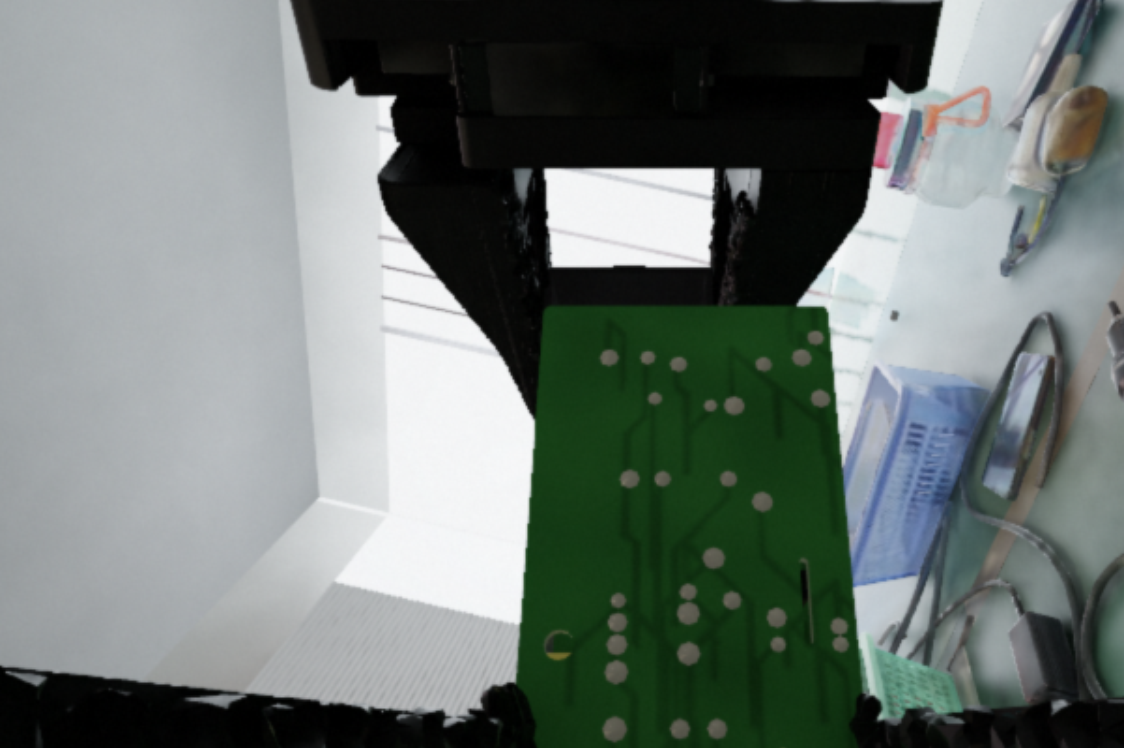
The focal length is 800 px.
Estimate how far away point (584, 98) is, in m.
0.129
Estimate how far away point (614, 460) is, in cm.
9.3
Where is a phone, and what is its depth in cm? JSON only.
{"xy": [1038, 371], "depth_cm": 75.1}
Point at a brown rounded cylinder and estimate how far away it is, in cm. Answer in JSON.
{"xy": [1063, 156], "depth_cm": 76.9}
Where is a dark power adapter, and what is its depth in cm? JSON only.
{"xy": [1040, 642], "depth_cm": 59.5}
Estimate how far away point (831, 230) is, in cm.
14.6
